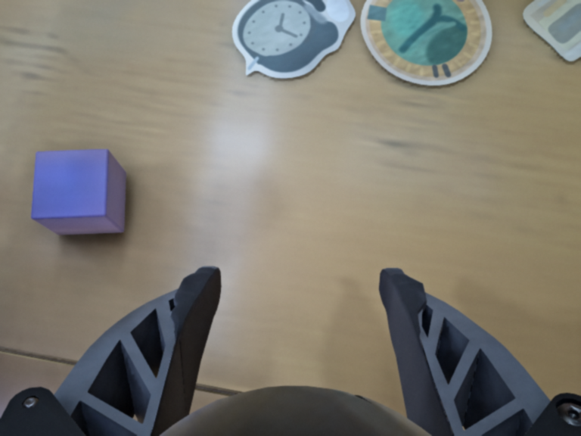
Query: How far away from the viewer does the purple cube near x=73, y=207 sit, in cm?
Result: 23.2 cm
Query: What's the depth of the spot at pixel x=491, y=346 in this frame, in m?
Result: 0.124 m
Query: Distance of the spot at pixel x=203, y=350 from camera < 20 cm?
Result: yes
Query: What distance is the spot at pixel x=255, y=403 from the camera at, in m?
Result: 0.035 m
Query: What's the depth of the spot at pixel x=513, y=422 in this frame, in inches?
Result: 4.3 in
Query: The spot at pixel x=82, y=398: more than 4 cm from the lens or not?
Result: yes
